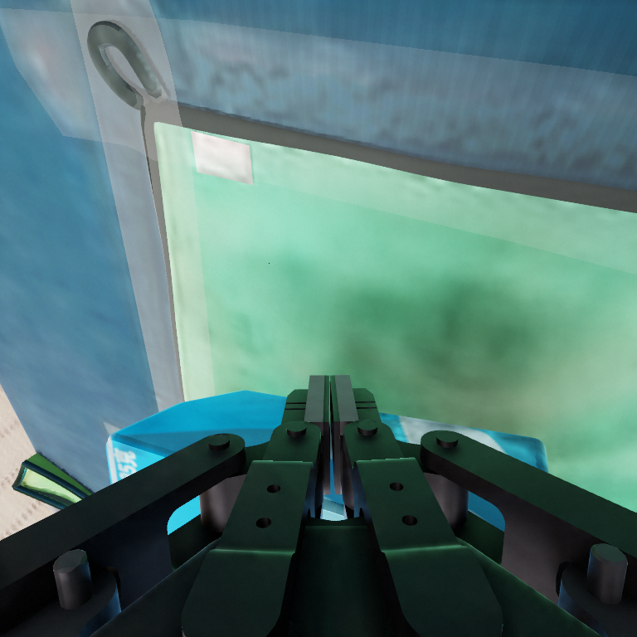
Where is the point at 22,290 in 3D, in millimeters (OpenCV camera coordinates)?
(-202, -19, 310)

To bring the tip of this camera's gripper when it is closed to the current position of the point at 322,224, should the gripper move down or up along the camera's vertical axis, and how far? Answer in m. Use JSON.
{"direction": "up", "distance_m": 0.068}

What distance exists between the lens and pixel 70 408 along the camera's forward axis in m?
0.384

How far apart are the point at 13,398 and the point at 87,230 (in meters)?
0.264

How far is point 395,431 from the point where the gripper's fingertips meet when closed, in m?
0.024

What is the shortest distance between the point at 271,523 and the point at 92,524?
0.112 ft

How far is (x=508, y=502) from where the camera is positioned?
8.8 centimetres

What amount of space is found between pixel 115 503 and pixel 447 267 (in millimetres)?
133

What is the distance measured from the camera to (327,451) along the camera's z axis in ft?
0.398

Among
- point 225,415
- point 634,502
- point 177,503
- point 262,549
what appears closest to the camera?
point 262,549

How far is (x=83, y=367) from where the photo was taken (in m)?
0.336

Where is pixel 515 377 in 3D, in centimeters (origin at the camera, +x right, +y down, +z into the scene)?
(8.1, 2.4, 18.6)

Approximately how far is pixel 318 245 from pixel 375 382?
2.92 inches

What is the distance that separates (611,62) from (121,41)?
167 mm

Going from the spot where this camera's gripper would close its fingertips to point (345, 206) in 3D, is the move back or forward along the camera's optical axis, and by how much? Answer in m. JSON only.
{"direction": "forward", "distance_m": 0.023}

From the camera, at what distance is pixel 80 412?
380 mm

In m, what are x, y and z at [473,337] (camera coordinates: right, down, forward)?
(0.063, 0.008, 0.183)

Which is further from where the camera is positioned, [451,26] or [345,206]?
[345,206]

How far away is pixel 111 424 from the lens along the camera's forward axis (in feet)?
1.211

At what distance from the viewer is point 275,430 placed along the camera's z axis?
11.3 cm

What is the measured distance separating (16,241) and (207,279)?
146 millimetres

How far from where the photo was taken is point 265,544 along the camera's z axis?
68 mm

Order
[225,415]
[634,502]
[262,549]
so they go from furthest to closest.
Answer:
[634,502] > [225,415] > [262,549]

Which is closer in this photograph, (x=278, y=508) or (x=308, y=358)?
(x=278, y=508)

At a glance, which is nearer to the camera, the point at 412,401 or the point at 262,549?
the point at 262,549

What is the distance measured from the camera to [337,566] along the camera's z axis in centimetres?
7.2

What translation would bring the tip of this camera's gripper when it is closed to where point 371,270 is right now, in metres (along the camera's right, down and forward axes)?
(0.018, -0.050, 0.034)
